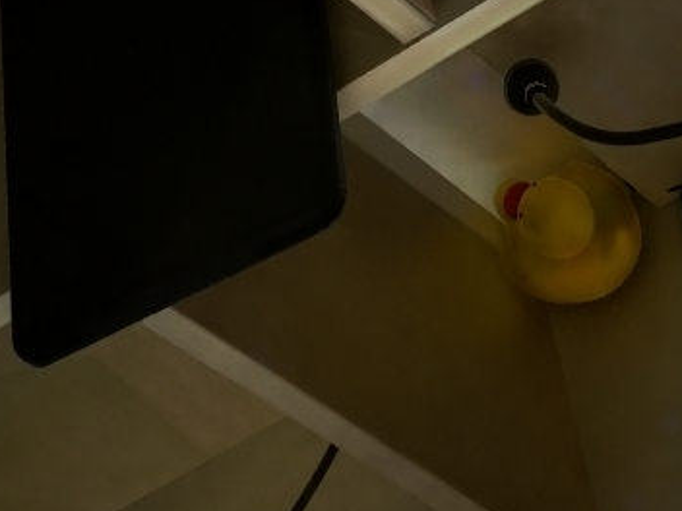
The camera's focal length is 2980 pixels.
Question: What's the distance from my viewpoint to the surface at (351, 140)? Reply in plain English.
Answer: The depth is 1.65m.

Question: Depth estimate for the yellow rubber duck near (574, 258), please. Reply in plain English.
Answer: About 1.73m from the camera.

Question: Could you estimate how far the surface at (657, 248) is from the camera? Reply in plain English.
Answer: 1.75m.

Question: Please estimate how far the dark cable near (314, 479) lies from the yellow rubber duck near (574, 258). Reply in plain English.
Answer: approx 0.20m

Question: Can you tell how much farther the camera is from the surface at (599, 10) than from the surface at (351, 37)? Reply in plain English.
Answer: 0.33m farther.

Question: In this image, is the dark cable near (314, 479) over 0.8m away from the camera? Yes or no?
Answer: yes

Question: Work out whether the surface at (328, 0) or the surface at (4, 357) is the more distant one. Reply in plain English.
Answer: The more distant is the surface at (4, 357).

